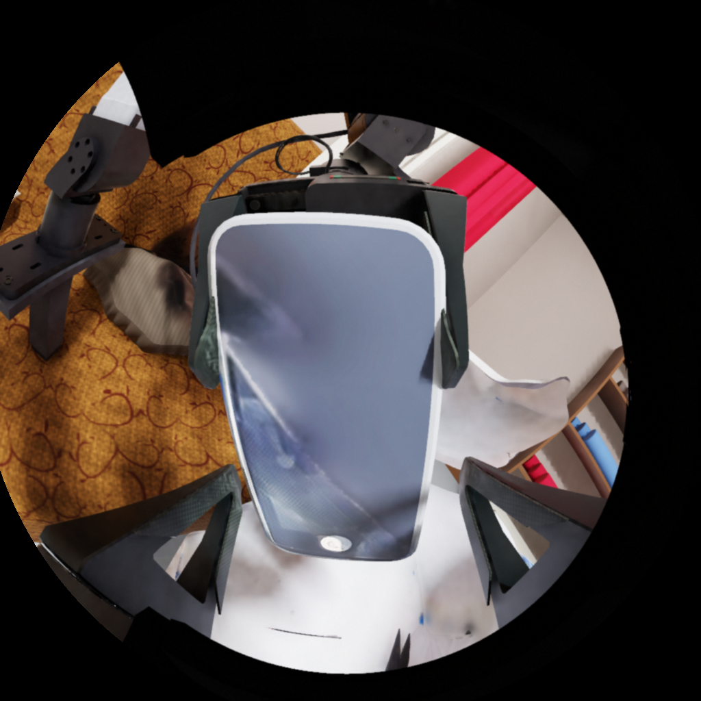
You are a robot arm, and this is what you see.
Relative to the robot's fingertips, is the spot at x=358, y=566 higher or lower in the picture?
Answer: Lower.
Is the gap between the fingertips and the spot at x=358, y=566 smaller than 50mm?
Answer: No.
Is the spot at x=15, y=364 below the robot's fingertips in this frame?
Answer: No.
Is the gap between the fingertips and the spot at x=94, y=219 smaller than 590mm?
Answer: Yes.
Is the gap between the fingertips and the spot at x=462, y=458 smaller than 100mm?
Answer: No.
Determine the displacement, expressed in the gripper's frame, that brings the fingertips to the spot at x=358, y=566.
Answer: Right by 7mm, down by 117mm, forward by 18mm.
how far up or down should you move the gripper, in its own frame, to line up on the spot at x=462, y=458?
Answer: Down by 190mm.
